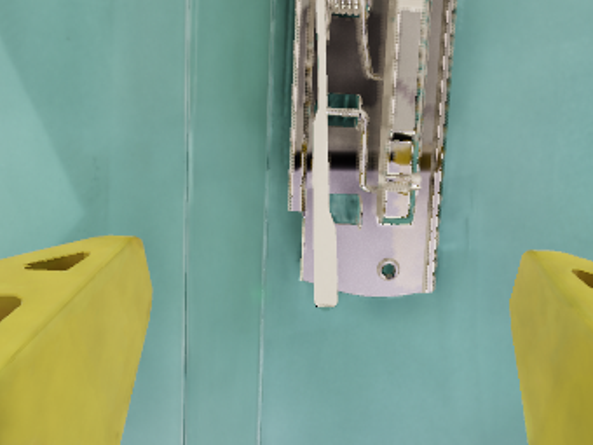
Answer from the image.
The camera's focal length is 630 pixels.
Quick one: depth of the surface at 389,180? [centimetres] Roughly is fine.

The surface at 389,180 sits about 14 centimetres away.

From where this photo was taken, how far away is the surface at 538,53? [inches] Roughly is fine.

It's about 5 inches away.

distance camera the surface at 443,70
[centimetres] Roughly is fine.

The depth is 13 centimetres.

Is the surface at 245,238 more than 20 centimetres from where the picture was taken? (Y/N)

N

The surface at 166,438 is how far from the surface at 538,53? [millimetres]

That's roughly 126 millimetres.

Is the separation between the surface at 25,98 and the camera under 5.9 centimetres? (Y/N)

N

